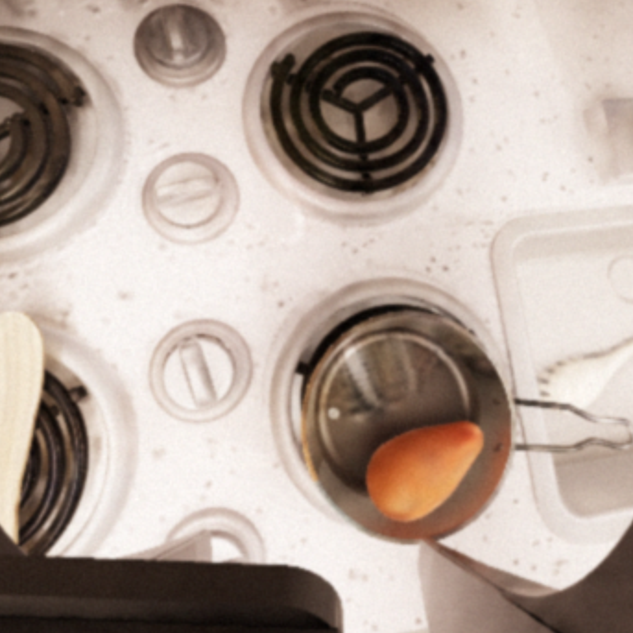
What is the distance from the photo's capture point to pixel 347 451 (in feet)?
0.774

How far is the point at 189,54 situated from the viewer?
234 millimetres

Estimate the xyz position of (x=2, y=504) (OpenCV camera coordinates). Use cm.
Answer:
(-13.9, 7.7, 22.4)

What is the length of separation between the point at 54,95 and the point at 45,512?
206mm

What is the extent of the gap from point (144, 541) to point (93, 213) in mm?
171

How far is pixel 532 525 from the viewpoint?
0.262m

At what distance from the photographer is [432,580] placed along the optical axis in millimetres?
134

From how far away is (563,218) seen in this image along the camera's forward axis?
0.260 meters

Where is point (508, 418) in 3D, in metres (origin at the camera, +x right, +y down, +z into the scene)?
(0.089, 0.041, 0.212)

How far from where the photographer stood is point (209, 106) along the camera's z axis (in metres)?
0.249

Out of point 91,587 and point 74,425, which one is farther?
point 74,425

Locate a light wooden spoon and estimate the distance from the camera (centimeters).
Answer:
(11, 342), 22.4 centimeters

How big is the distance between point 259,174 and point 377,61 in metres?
0.098

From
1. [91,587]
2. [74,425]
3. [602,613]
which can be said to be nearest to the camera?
[91,587]

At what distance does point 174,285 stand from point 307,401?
103 mm

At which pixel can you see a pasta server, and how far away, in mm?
[571,381], 313 mm

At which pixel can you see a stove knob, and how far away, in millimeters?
(165, 41), 236 millimeters

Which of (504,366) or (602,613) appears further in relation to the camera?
(504,366)

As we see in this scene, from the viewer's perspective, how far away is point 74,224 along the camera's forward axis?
239 millimetres

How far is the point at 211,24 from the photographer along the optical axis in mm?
243
